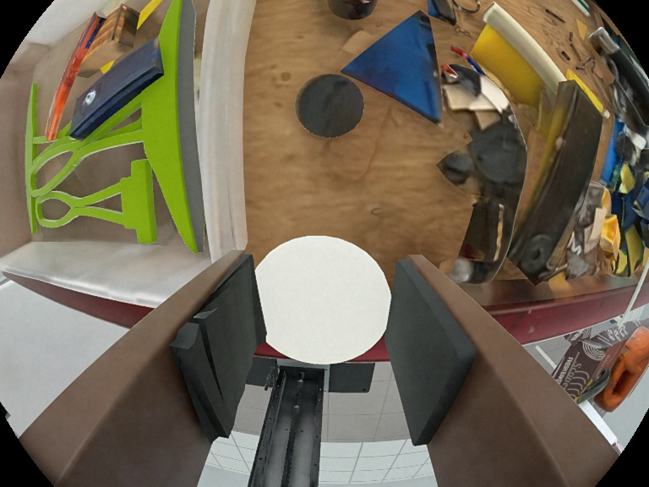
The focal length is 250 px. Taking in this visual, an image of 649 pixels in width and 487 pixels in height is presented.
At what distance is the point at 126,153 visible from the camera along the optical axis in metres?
0.124

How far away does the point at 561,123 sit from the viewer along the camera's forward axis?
9.0 cm

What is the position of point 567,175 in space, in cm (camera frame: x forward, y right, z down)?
(9.6, 14.6, -4.1)

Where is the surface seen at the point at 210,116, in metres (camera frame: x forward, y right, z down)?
(0.068, -0.037, -0.041)

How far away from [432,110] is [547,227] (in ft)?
0.328

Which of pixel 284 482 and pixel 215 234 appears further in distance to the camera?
pixel 284 482

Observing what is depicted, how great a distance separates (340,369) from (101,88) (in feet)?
2.818

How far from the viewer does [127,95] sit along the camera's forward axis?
0.096 metres

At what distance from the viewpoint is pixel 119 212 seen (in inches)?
5.24

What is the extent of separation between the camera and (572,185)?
97mm

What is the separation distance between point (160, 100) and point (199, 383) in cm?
14.4

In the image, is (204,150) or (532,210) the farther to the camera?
(532,210)

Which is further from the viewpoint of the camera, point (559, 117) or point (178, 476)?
point (559, 117)

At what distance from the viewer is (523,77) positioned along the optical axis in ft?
0.323

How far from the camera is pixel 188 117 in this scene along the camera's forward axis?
0.108 m

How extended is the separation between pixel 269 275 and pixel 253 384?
92.5 centimetres

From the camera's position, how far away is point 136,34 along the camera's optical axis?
0.319 ft

